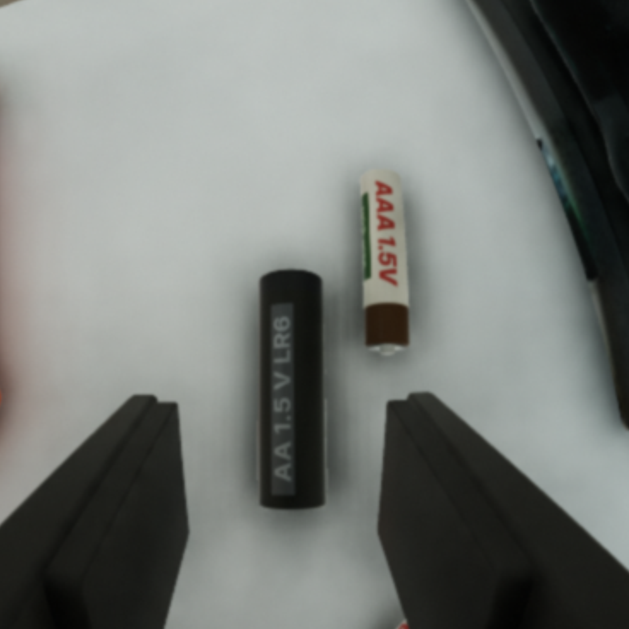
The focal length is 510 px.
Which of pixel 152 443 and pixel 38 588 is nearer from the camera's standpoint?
pixel 38 588

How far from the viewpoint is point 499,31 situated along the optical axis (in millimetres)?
139

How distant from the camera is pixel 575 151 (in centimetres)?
11.9

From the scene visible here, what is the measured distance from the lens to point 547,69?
0.12m

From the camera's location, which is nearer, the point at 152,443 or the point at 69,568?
the point at 69,568

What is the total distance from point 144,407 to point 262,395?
3.9 cm

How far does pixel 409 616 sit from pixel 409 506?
0.045 ft

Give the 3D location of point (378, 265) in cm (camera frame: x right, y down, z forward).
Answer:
(1.4, -1.1, 11.2)

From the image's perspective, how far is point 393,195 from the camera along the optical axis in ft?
0.38

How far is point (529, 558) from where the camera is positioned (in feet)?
0.11

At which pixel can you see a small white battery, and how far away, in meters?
(385, 284), 0.110 meters

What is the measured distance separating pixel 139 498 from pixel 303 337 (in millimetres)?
59

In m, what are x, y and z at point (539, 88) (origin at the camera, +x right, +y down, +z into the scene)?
(0.065, -0.066, 0.128)

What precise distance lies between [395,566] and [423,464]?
19mm

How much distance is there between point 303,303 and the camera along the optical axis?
103 mm

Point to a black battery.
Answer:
(298, 477)

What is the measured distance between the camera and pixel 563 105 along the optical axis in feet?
0.40

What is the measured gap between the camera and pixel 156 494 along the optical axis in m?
0.05
